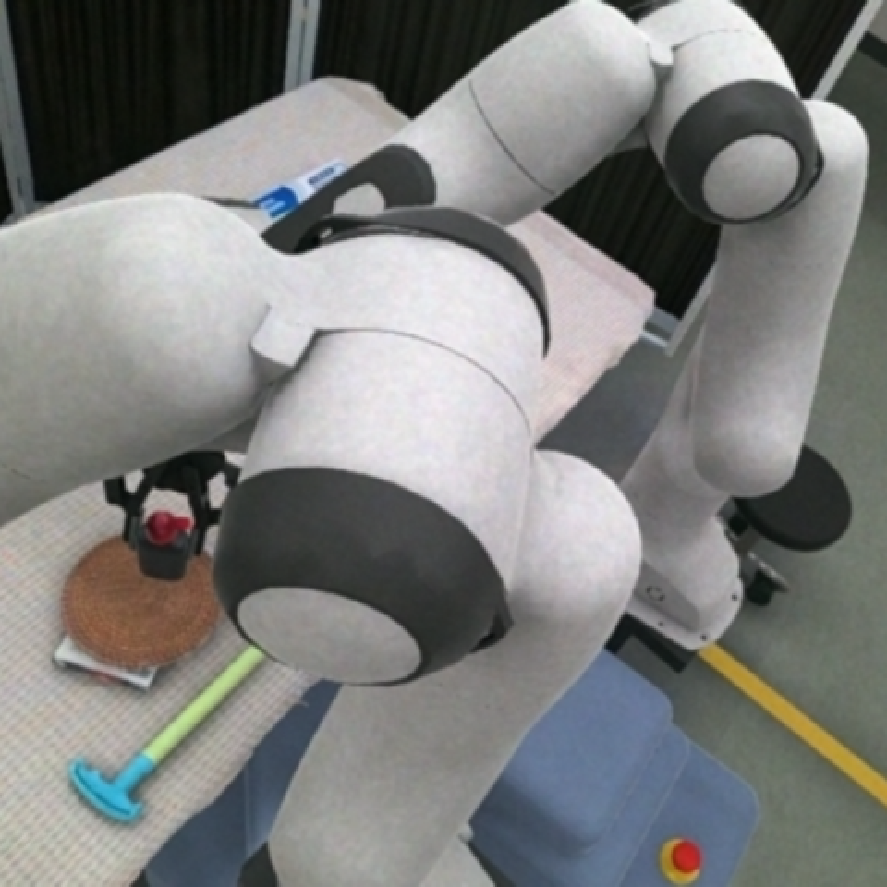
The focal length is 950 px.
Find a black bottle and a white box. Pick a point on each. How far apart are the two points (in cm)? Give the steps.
Black bottle: at (161, 560), depth ~ 91.9 cm
White box: at (76, 656), depth ~ 94.3 cm
Difference across the image ~ 13.6 cm
Depth difference = 94.3 - 91.9 = 2.4 cm
Distance = sqrt(difference across the image**2 + depth difference**2) = sqrt(13.6**2 + 2.4**2) = 13.8 cm
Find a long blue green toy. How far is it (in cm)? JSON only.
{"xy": [244, 664], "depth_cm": 98.3}
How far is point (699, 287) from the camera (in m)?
2.372
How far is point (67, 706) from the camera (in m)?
0.930
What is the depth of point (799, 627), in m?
2.138
